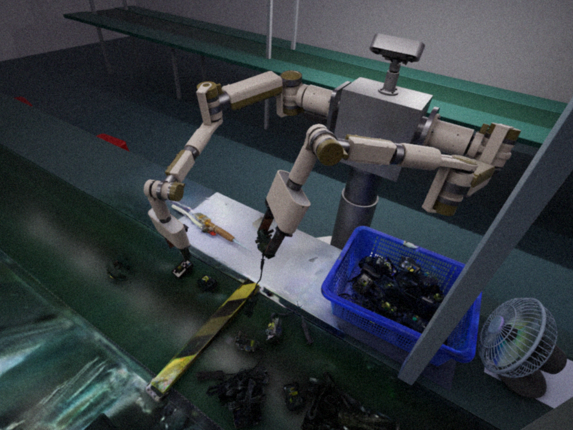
The yellow black striped barrier at (241, 298) and the desk fan at (526, 343): which of them is farther from the lens?
The yellow black striped barrier.

Point (304, 197) is how far from the camera? Give it in cm.
75.9 cm.

Tell me the distance from the viewpoint to point (318, 120). Give it in cm.
127.1 cm.

Estimate depth: point (406, 120). Give it in cm.
105.7 cm.

how far is the desk fan at (526, 343) from point (213, 354) in real life
Give it in cm.
88.1 cm.

